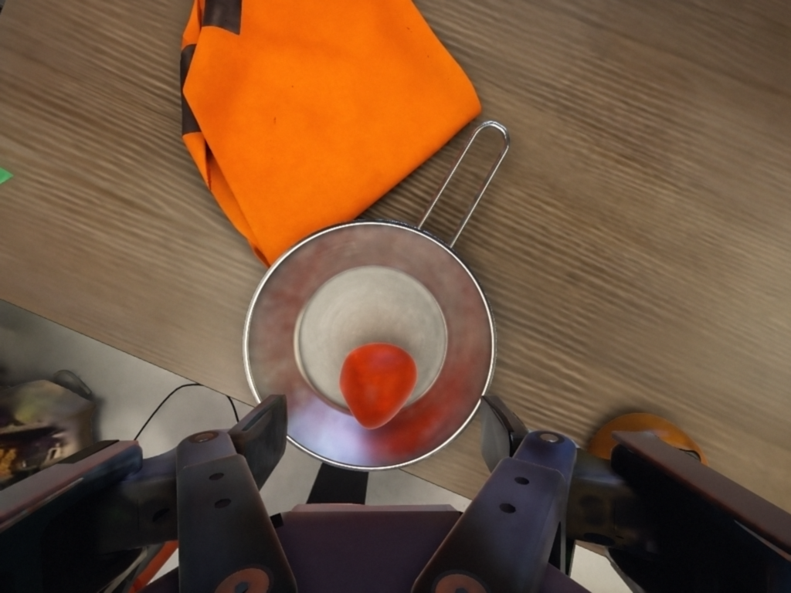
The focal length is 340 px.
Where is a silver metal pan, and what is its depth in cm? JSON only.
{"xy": [317, 298], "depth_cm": 20.8}
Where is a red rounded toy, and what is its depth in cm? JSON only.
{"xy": [363, 384], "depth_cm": 16.9}
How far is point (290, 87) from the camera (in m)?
0.19
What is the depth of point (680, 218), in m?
0.21
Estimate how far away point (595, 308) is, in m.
0.21
